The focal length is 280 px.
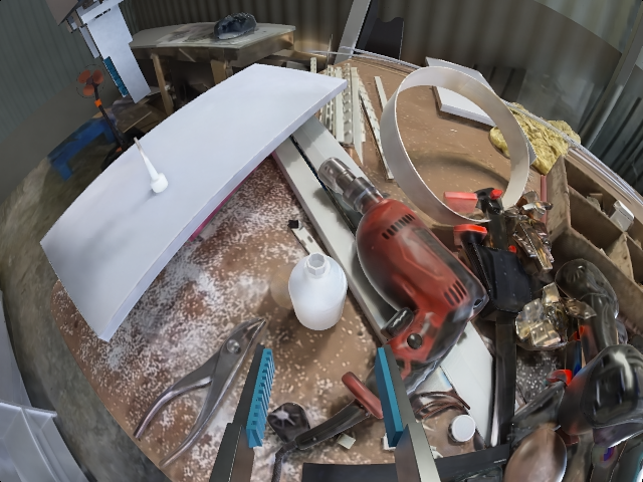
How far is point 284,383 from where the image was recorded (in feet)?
0.791

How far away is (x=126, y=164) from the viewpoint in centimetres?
29.7

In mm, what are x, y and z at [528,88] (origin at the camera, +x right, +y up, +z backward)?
(869, 637, -802)

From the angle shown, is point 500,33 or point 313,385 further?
point 500,33

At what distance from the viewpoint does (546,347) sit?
232mm

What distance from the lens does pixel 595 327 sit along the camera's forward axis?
0.617 feet

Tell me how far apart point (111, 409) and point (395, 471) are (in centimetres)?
29.7

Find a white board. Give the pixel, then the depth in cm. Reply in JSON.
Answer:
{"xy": [207, 138], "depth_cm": 31.7}

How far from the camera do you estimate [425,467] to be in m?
0.063

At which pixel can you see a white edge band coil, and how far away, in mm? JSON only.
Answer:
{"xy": [392, 138], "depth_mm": 305}

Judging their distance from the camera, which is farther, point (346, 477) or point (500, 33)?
point (500, 33)

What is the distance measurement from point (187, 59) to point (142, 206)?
4.577ft

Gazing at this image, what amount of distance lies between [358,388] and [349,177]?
229 millimetres

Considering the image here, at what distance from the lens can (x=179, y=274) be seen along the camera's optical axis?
0.995 feet

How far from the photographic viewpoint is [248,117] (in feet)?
1.116

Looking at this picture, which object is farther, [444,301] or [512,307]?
[512,307]

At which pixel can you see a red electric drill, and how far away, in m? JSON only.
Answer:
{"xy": [409, 278], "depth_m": 0.235}

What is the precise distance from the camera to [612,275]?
230 millimetres

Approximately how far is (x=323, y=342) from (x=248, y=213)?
0.193 metres

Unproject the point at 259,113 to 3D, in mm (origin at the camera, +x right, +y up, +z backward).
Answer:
(-85, 174, -345)

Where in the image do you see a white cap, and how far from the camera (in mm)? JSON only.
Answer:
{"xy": [459, 426], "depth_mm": 204}
